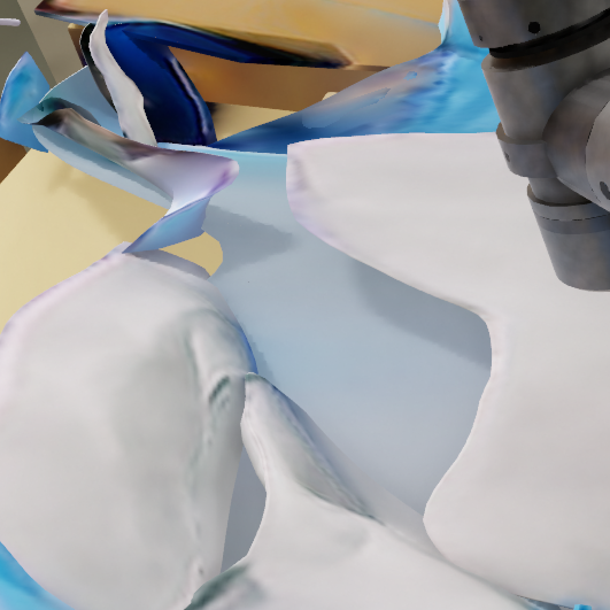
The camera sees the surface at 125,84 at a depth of 75.3 cm.
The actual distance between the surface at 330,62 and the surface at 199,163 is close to 19.0 cm.
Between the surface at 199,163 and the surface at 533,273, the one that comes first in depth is the surface at 533,273.
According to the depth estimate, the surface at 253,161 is 67.8 cm from the camera.
